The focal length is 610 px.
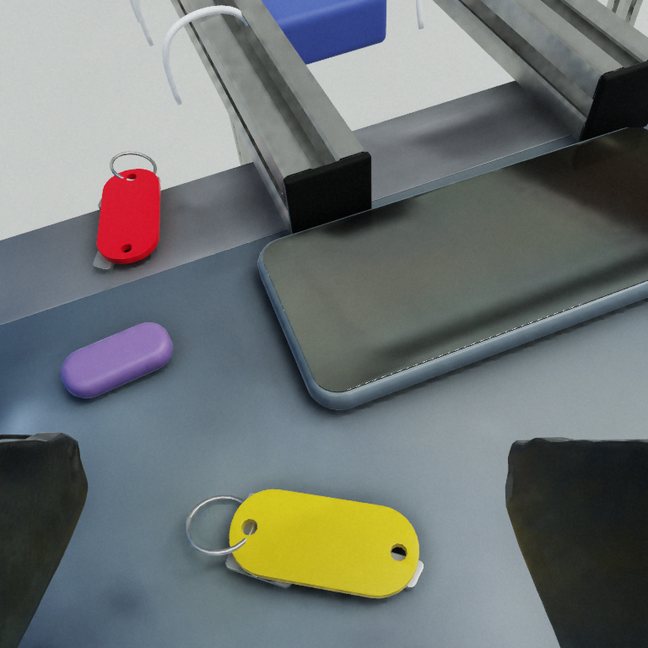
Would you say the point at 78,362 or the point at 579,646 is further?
the point at 78,362

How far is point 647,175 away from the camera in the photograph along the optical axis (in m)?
0.214

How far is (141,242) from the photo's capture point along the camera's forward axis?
21.7cm

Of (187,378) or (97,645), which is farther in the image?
(187,378)

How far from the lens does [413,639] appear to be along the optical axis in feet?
0.470

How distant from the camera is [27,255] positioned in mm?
225

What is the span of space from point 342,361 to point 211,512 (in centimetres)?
5.5

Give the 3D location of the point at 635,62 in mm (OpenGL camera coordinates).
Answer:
(116, 97, -227)

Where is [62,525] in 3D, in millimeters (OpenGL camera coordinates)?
(-41, -32, -96)

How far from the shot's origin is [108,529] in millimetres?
163

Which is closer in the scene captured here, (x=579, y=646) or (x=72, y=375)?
(x=579, y=646)

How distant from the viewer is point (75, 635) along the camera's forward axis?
0.149 meters

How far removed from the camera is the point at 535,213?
207mm

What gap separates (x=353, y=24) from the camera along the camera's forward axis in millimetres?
291

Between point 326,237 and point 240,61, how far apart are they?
85mm

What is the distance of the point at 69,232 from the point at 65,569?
0.411 ft

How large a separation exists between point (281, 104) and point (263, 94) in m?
0.012
